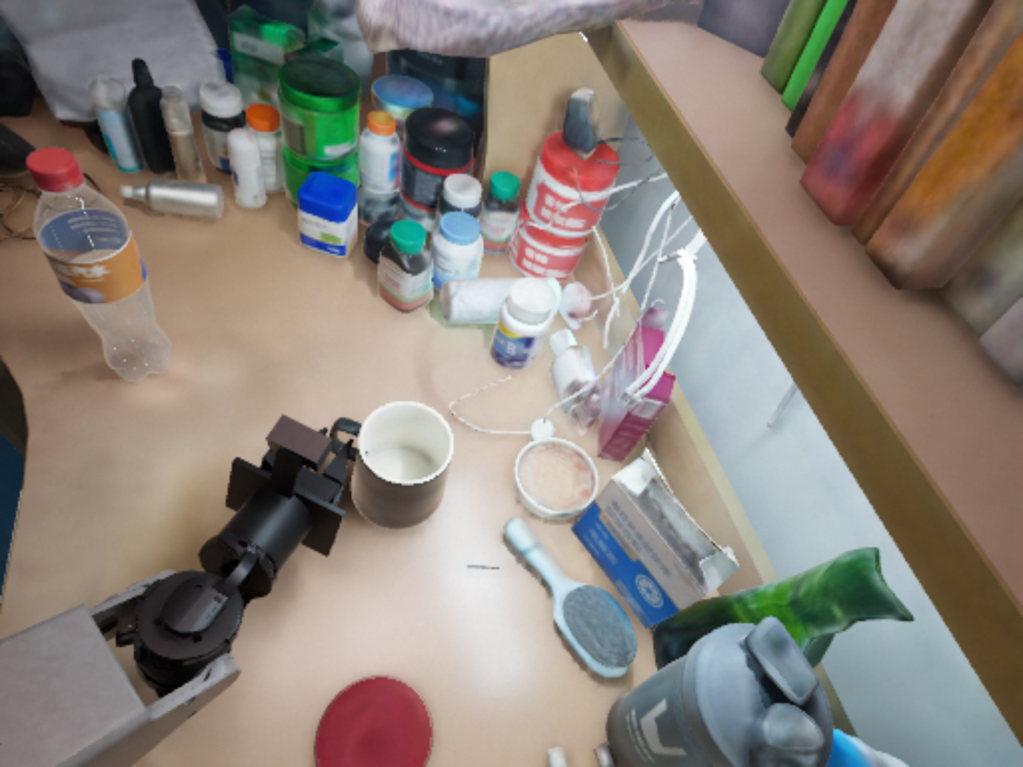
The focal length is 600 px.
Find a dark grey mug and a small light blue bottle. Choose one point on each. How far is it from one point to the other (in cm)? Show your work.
Dark grey mug: at (390, 446), depth ~ 64.7 cm
Small light blue bottle: at (118, 128), depth ~ 75.3 cm
Offset across the image ~ 53.1 cm
Depth offset = 75.3 - 64.7 = 10.6 cm
Distance = sqrt(offset across the image**2 + depth offset**2) = sqrt(53.1**2 + 10.6**2) = 54.1 cm
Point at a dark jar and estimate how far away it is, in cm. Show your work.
Location: (432, 148)
Edges: (401, 154), (473, 159)
Size in pixels = sqrt((473 - 401)**2 + (159 - 154)**2) = 72 px
True size ~ 9.4 cm
Depth = focal length * true size / size in pixels = 600 * 9.4 / 72 = 78.3 cm
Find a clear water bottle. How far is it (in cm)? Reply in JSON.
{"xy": [110, 294], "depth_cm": 52.5}
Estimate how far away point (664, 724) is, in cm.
43.3
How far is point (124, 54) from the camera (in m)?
0.816
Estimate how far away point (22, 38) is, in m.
0.783
